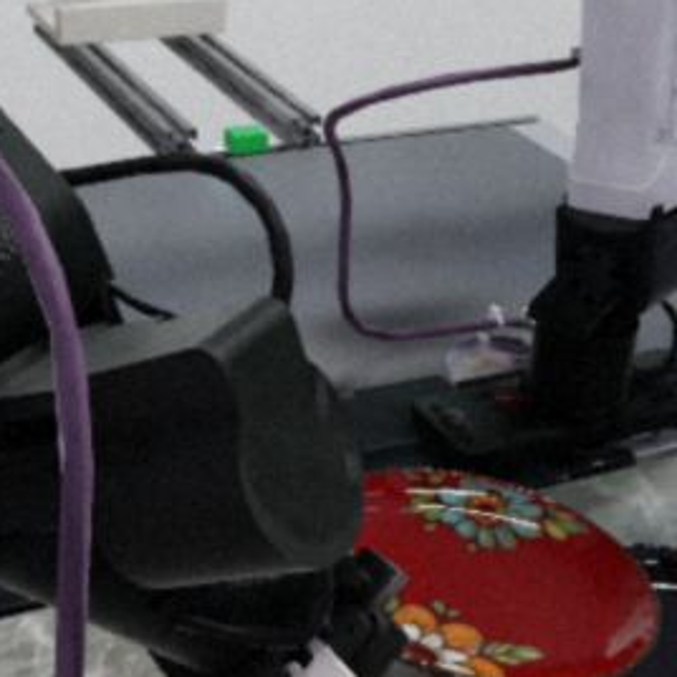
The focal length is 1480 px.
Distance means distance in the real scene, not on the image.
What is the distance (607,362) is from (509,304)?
206 mm

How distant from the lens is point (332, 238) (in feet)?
3.826

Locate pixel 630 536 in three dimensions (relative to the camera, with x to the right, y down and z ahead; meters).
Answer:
(0.164, 0.112, 0.836)

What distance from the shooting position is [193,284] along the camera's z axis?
1.078 meters

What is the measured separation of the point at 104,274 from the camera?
459 millimetres

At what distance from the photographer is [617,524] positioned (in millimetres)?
847

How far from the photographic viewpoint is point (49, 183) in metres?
0.432

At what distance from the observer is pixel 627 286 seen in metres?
0.839

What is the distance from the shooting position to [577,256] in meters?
0.849

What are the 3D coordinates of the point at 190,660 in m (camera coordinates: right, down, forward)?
(-0.048, 0.104, 0.477)

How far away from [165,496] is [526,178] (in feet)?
3.170

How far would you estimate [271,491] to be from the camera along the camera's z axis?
14.89 inches

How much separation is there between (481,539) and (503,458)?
192mm

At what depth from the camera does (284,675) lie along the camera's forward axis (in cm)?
47.2

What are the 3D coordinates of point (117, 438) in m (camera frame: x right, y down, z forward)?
(-0.059, 0.027, 0.397)
